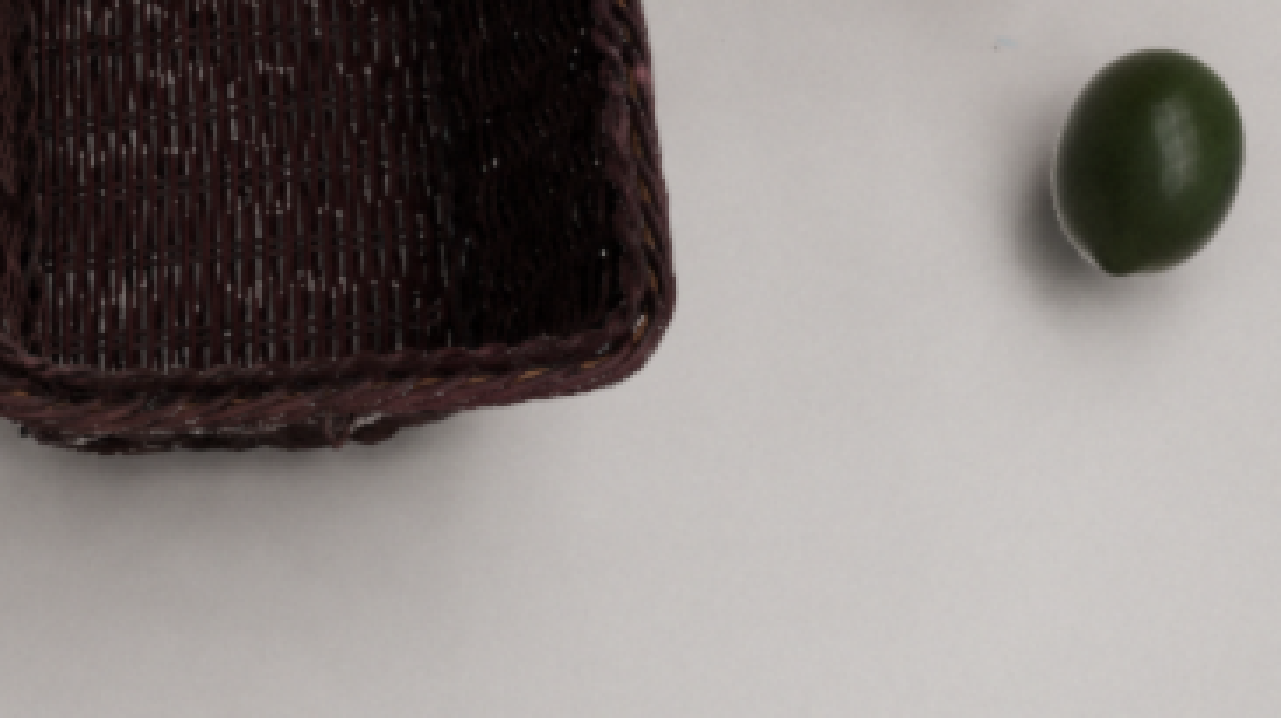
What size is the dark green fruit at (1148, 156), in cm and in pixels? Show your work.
Real size ≈ 7.0 cm
Edge pixels: (1148, 49), (1148, 275)
Size in pixels = 275 − 49 = 226 px
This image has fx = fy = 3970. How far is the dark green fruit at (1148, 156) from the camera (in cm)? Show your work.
Depth = focal length × real size ÷ size in pixels = 3970 × 7.0 ÷ 226 = 123.0 cm
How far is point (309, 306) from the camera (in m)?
1.138
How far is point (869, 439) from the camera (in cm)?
118.4
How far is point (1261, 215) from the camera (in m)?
1.270
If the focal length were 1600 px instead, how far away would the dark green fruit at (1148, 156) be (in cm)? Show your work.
Depth = focal length × real size ÷ size in pixels = 1600 × 7.0 ÷ 226 = 49.6 cm
